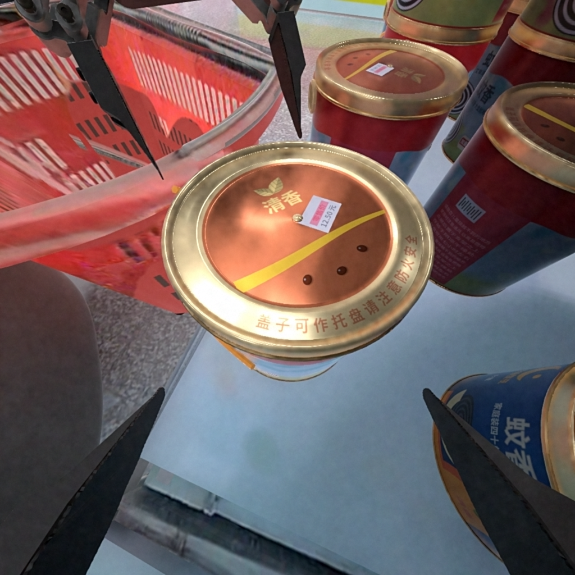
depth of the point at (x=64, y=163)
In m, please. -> 0.455 m
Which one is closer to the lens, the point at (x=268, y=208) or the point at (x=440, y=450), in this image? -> The point at (x=268, y=208)
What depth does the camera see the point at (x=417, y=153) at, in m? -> 0.210 m
